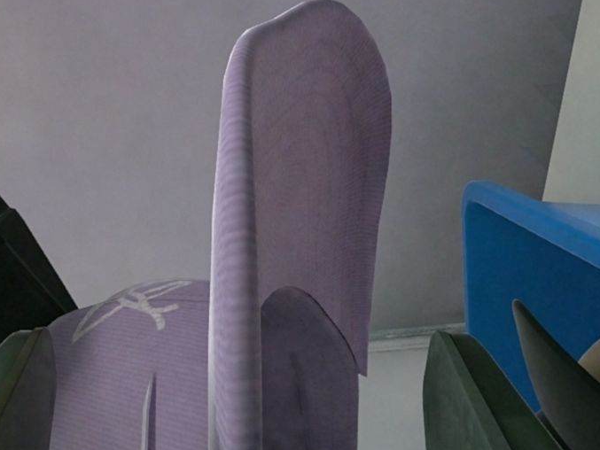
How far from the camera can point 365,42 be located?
0.597 feet

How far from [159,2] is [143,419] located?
53.8 centimetres

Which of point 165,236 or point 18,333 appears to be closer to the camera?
point 18,333

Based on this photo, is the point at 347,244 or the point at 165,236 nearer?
the point at 347,244

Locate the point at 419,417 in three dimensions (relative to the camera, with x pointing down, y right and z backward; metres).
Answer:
(0.230, 0.142, -0.822)

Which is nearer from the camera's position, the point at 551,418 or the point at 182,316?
the point at 182,316

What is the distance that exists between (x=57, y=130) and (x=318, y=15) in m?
0.59

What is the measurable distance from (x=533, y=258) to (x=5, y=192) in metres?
0.55

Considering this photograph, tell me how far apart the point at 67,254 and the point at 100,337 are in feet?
2.14

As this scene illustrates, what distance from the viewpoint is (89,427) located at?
157 millimetres

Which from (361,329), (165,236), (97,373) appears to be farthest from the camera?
(165,236)

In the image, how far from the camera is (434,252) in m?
0.84

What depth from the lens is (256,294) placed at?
0.262 feet

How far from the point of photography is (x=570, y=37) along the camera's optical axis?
0.69 meters

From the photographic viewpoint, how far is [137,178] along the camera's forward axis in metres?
0.73

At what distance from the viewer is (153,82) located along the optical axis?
0.66m

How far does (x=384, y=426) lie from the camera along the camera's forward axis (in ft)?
2.67

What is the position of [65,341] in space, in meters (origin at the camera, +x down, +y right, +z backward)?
(0.032, -0.065, -0.180)

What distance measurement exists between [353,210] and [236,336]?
0.14 metres

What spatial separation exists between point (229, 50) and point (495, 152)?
32.4cm

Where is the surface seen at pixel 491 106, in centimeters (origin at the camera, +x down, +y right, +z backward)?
(-12.8, 20.5, -72.7)

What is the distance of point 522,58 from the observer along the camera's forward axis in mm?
696

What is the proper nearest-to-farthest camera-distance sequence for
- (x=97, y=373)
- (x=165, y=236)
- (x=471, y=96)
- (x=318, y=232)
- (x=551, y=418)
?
(x=97, y=373) < (x=318, y=232) < (x=551, y=418) < (x=471, y=96) < (x=165, y=236)
